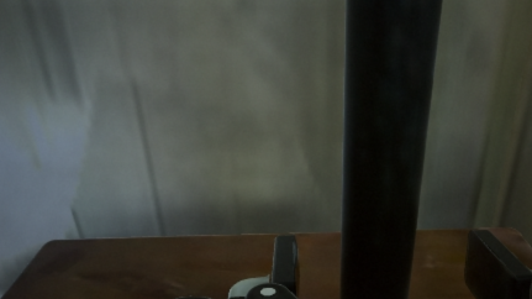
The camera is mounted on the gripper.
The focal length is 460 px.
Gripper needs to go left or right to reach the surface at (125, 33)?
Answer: Left, as far as I can tell.
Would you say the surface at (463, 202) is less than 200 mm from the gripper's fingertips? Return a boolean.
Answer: false
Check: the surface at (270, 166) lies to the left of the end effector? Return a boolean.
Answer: true
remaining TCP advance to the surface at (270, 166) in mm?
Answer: 315 mm from the fingertips.
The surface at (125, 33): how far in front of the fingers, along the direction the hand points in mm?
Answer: 274 mm ahead.
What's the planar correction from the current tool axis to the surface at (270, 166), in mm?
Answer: Move 56 mm left and 49 mm down.
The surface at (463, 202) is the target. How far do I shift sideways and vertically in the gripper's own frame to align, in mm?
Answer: Go 171 mm right and 106 mm down.
